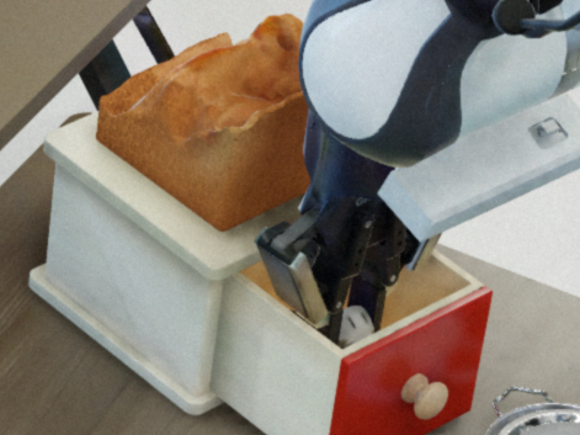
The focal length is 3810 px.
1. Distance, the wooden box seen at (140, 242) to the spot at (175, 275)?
I get 0.1 ft.
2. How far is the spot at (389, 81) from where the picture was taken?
Estimated at 6.1 ft.
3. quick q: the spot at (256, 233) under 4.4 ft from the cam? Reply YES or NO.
NO
